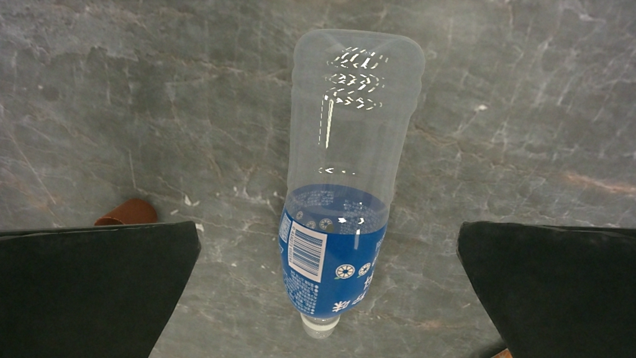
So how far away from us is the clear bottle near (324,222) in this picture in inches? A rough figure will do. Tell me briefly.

About 6 inches from the camera.

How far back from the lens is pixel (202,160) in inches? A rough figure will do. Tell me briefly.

Around 8 inches.

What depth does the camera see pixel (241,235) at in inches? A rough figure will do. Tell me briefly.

Roughly 9 inches.

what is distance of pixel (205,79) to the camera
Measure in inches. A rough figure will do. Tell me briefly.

Estimated at 7 inches.

